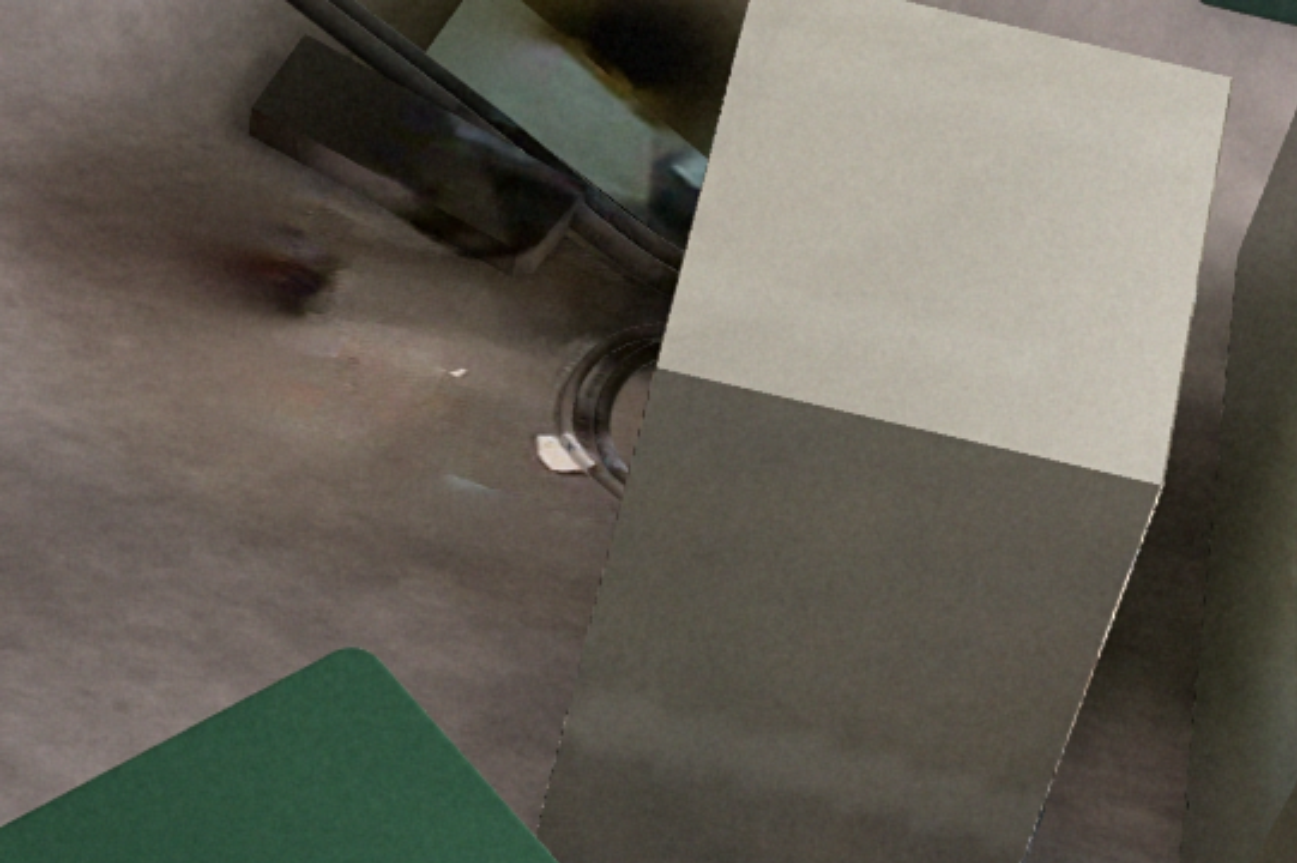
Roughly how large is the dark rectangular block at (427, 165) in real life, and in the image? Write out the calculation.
Actual size: about 24.6 cm
Edges: (271, 81), (560, 238)
Apparent size = sqrt((560 - 271)^2 + (238 - 81)^2) = 329 px
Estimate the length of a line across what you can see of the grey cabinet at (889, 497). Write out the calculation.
Actual size: about 30.2 cm
Edges: (637, 433), (1134, 560)
Apparent size = sqrt((1134 - 637)^2 + (560 - 433)^2) = 513 px
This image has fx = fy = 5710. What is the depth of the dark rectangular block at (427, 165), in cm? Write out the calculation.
Distance = focal length * actual size / apparent size = 5710 * 24.6 / 329 = 426.9 cm
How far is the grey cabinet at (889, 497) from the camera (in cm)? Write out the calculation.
Distance = focal length * actual size / apparent size = 5710 * 30.2 / 513 = 336.1 cm
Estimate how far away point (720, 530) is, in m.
3.407
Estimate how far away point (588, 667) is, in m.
3.528
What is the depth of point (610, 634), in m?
3.499
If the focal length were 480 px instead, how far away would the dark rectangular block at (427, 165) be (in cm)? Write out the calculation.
Distance = focal length * actual size / apparent size = 480 * 24.6 / 329 = 35.9 cm
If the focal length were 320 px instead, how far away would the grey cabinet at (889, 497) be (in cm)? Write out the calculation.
Distance = focal length * actual size / apparent size = 320 * 30.2 / 513 = 18.8 cm
